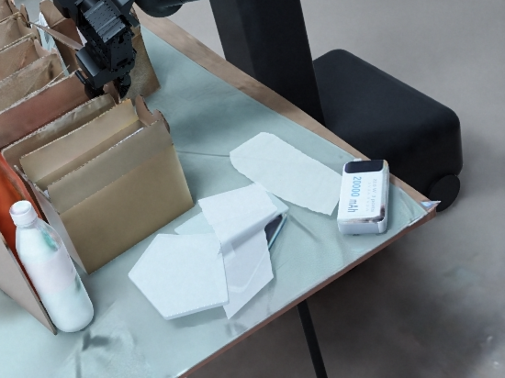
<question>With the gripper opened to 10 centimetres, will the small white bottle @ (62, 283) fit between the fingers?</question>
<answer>yes</answer>
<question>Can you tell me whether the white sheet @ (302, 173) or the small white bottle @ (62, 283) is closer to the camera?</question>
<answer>The small white bottle, by the look of it.</answer>
